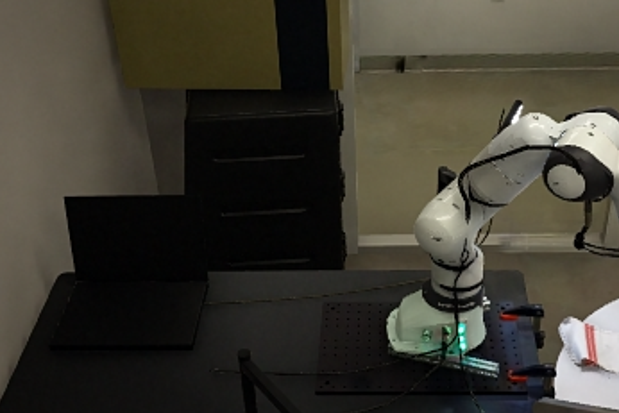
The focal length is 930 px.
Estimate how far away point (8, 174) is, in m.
2.214
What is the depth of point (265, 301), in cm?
228.9
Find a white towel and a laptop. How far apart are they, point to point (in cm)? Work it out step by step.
White towel: at (610, 353), depth: about 229.3 cm
Laptop: at (147, 240), depth: about 230.4 cm
Difference across the image: about 118.3 cm
Depth difference = 230.4 - 229.3 = 1.1 cm
Distance = sqrt(difference across the image^2 + depth difference^2) = sqrt(118.3^2 + 1.1^2) = 118.3 cm
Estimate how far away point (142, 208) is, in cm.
227.2
